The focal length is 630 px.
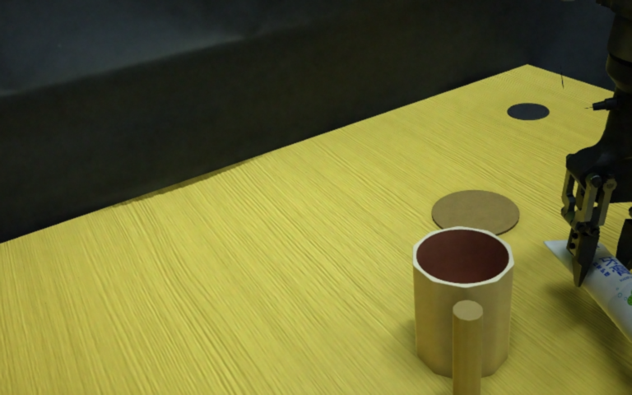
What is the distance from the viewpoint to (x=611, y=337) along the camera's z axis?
1.815ft

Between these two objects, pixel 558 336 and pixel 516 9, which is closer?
pixel 558 336

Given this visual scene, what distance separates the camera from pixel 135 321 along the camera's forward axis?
2.116 feet

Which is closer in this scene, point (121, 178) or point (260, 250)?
point (260, 250)

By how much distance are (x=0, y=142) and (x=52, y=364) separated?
0.280m

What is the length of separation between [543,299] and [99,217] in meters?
0.563

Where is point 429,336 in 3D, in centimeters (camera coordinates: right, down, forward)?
(9.5, 11.7, 52.5)

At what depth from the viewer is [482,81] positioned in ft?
3.560

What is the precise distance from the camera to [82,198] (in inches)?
33.00

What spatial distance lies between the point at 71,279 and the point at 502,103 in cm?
69.0

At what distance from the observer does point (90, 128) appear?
0.754 metres

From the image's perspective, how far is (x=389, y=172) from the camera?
0.851 metres

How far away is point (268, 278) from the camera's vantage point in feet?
2.234

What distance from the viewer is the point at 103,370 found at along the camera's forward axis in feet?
1.933

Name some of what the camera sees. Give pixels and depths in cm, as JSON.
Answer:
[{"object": "tan cup", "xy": [467, 327], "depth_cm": 45.1}]

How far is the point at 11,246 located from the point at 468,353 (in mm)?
606

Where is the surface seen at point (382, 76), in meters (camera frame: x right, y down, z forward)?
(0.103, -0.188, 0.974)

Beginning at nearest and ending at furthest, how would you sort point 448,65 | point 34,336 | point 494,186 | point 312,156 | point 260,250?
point 34,336, point 260,250, point 494,186, point 312,156, point 448,65
